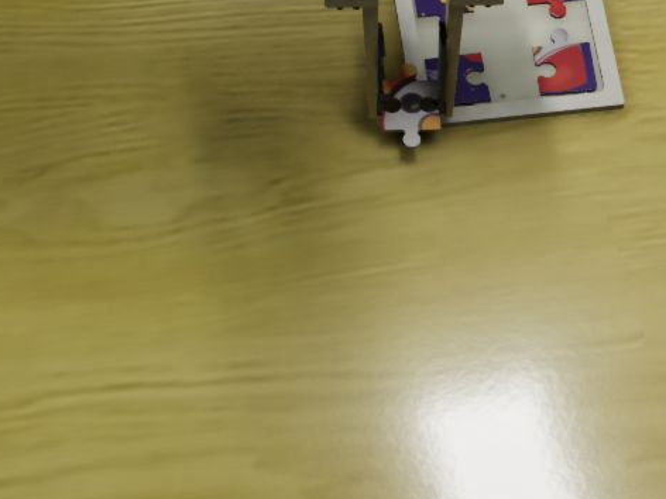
The distance from the camera to the surface at (x=567, y=231) is 1.37 m.
Going straight from the white puzzle board at (x=505, y=48) to the surface at (x=155, y=81) covers 0.18 m.
The white puzzle board at (x=505, y=48) sits 1.43 m from the camera.
Looking through the camera, the surface at (x=246, y=334) is about 1.34 m away.
The surface at (x=282, y=241) has a depth from the camera of 1.37 m.
Measured in 3D, the distance from the surface at (x=340, y=23) to the surface at (x=299, y=95) is 0.05 m.
Judging by eye, the surface at (x=597, y=245) is 1.37 m from the camera.
Judging by eye, the surface at (x=299, y=95) is 1.41 m from the camera.
